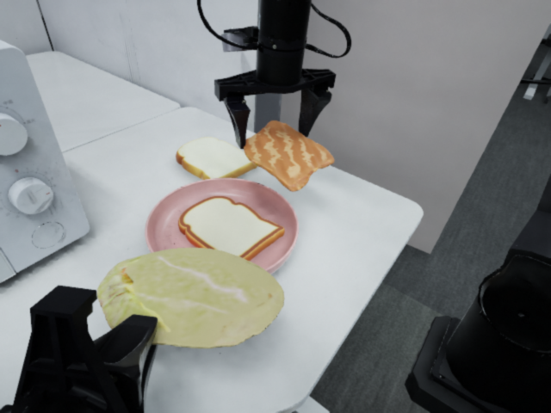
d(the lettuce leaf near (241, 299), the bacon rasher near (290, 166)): 8 inches
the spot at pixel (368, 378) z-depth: 43 inches
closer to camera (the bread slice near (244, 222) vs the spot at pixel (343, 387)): The bread slice near (244, 222)
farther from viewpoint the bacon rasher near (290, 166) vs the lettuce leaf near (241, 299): The bacon rasher
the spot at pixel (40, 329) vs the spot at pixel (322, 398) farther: The spot at pixel (322, 398)
